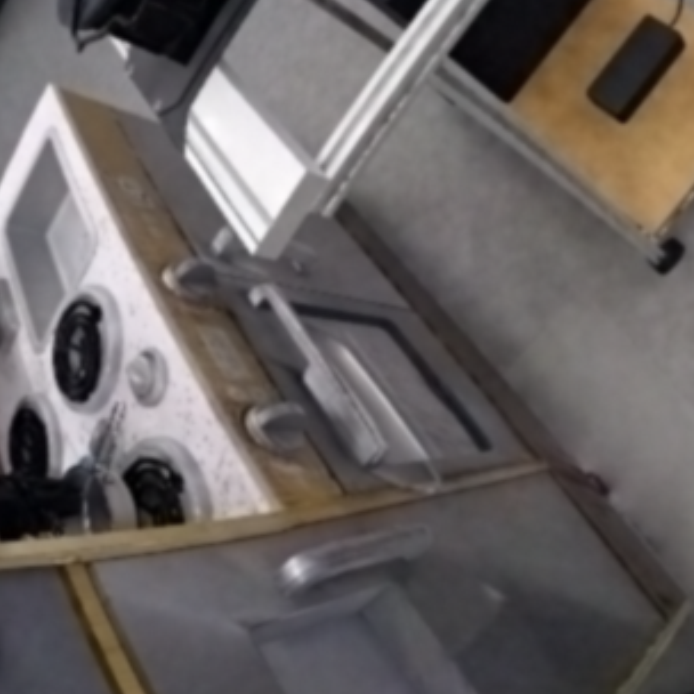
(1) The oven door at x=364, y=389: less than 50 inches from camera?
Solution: Yes.
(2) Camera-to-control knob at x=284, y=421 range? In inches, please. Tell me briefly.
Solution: The control knob at x=284, y=421 sits about 21.5 inches away.
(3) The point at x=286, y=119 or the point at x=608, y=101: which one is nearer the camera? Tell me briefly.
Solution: The point at x=608, y=101, it seems.
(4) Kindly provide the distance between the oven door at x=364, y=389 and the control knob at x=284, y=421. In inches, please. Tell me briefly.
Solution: Roughly 9.0 inches in a straight line.
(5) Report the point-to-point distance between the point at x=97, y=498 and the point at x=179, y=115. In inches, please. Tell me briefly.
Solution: Roughly 13.1 inches.
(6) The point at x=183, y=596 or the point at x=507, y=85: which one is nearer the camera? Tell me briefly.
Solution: The point at x=183, y=596 is closer.
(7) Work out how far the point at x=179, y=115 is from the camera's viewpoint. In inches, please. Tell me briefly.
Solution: Maybe 17.6 inches.
